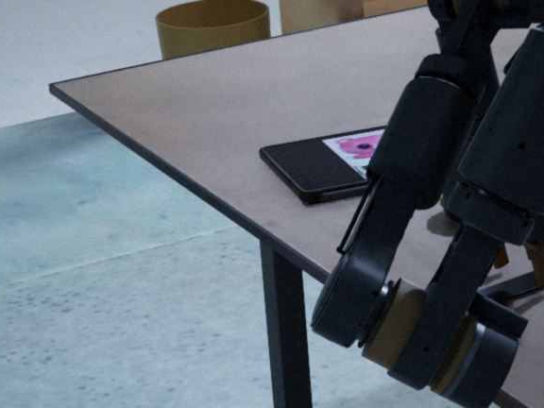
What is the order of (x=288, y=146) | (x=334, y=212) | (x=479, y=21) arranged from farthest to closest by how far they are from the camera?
(x=288, y=146)
(x=334, y=212)
(x=479, y=21)

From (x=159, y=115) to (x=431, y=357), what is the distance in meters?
0.94

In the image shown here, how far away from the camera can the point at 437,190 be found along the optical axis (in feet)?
4.12

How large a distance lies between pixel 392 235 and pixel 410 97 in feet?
0.39

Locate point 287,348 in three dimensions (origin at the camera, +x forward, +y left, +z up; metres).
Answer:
(2.399, -0.023, -0.212)

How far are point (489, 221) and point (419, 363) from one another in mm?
115

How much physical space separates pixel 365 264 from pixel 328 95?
90.0 centimetres

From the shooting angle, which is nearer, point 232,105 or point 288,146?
point 288,146

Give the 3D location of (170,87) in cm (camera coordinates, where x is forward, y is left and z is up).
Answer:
(217.9, 13.5, 15.5)

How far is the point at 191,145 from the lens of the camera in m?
1.95

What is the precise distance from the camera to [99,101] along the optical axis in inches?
84.39

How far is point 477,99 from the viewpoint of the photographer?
1300 mm

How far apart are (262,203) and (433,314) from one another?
0.58m

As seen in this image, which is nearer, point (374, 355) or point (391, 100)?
point (374, 355)

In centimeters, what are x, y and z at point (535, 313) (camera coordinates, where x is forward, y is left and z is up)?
(145.6, -23.3, -9.7)

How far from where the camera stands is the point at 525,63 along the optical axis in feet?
3.86

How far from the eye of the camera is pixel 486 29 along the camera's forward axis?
4.370ft

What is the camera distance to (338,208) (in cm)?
172.6

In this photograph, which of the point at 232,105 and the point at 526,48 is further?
the point at 232,105

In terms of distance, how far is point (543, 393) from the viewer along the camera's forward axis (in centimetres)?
131.7

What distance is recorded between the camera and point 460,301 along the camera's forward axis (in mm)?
1197

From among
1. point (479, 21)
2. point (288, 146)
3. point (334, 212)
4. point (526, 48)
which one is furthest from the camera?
point (288, 146)

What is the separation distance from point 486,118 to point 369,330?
0.578 ft
